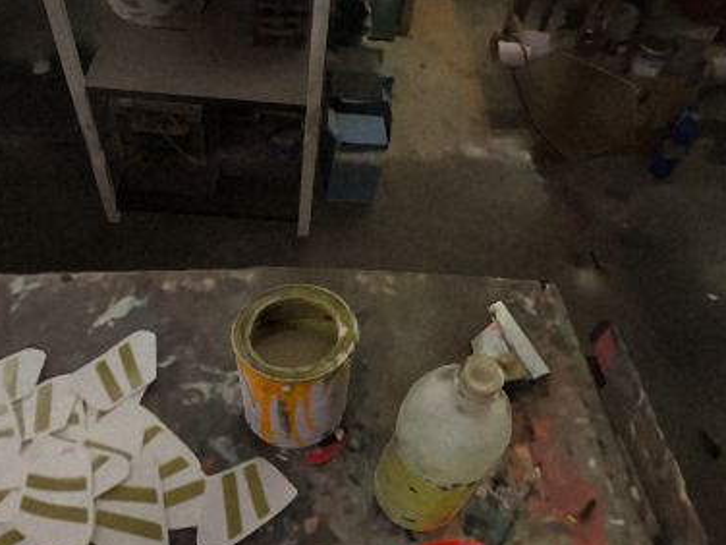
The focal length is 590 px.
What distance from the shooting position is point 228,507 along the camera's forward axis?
1.821 feet

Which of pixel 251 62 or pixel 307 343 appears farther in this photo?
pixel 251 62

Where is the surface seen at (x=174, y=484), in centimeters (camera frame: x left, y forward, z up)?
(18.6, 56.2, -20.9)

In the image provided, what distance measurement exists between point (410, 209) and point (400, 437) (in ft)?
5.370

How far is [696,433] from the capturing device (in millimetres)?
1661

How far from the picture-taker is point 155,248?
1.807m

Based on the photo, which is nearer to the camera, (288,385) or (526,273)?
(288,385)

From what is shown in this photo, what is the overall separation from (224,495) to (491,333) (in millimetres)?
366

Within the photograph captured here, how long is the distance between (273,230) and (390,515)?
4.765ft

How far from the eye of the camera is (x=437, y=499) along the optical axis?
19.63 inches

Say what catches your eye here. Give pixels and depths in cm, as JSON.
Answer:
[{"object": "plastic bottle", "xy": [446, 428], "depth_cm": 44.0}, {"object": "scraper", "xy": [535, 370], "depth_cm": 70.0}, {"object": "open paint can", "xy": [280, 341], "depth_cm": 61.7}]

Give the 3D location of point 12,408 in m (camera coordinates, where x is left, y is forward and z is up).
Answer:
(0.362, 0.582, -0.140)

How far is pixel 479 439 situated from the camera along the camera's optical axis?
1.443 feet

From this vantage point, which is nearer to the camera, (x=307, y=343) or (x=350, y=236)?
(x=307, y=343)

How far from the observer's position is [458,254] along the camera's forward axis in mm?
1971

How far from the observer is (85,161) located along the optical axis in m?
2.006

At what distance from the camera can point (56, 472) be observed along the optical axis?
544 mm

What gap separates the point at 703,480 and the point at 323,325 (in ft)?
4.683
